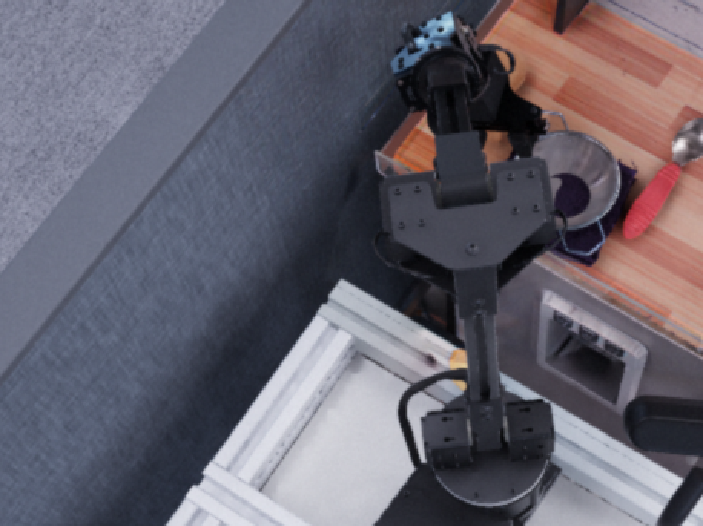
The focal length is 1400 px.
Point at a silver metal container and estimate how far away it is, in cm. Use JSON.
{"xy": [603, 193], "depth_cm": 122.5}
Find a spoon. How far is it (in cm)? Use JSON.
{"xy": [696, 143], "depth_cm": 125.0}
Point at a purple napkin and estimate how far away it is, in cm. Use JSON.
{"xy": [567, 201], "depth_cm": 123.5}
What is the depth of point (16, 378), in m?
1.047
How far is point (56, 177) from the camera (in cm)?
195.0
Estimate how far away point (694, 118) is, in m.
1.261
